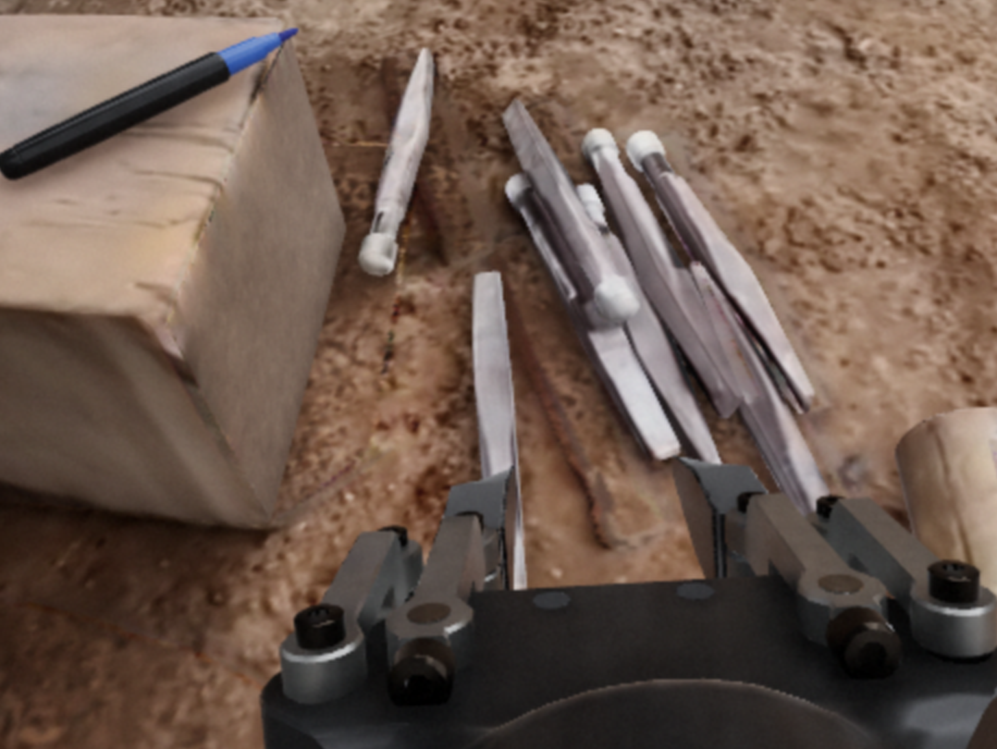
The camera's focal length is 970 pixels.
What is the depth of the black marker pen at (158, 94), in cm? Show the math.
Actual size: about 13.7 cm
Edges: (0, 171), (296, 28)
Size in the image = sqrt((296 - 0)^2 + (171 - 28)^2) = 329 px
Distance from the camera = focal length * actual size / size in the image = 970 * 13.7 / 329 = 40.4 cm
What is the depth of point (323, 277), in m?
0.53
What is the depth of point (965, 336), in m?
0.50
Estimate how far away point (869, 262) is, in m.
0.54
